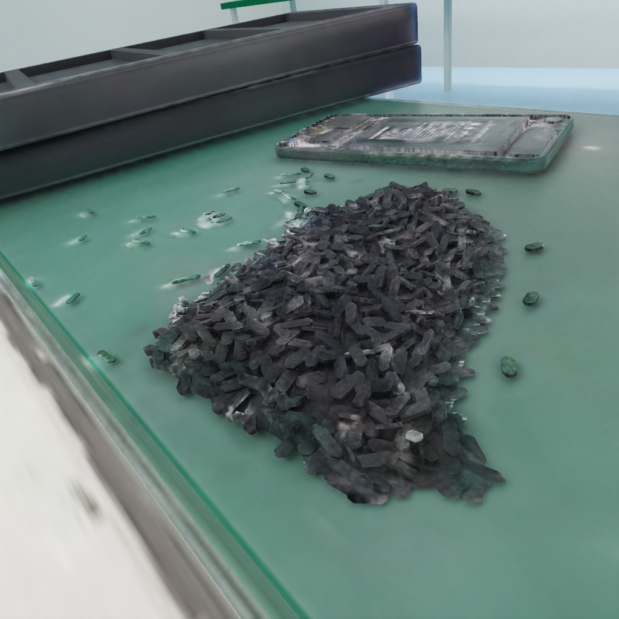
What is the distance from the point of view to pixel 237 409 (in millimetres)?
134

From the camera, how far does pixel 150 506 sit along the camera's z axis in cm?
11.3

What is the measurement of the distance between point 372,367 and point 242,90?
312 mm

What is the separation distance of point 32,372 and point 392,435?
0.396 feet

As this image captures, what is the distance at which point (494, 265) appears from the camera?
175mm

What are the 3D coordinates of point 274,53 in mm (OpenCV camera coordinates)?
(-27, -193, 372)

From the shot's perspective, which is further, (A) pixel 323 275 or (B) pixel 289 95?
(B) pixel 289 95

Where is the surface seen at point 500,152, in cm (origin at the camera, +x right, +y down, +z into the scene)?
(9.7, -8.0, 24.9)

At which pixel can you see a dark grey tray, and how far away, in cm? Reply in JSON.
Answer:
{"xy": [153, 63], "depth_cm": 33.4}

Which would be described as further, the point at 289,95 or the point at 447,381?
the point at 289,95

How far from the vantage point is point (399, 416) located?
11.9 centimetres

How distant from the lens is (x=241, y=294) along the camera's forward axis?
0.542ft

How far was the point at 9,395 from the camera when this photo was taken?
0.155 metres

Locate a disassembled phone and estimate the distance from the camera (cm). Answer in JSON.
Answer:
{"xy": [349, 139], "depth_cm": 30.5}

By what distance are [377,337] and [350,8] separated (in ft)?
1.441

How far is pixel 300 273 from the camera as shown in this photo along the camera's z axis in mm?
169

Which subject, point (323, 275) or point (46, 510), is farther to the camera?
point (323, 275)

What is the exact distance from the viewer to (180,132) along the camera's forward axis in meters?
0.365

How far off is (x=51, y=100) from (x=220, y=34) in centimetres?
23.0
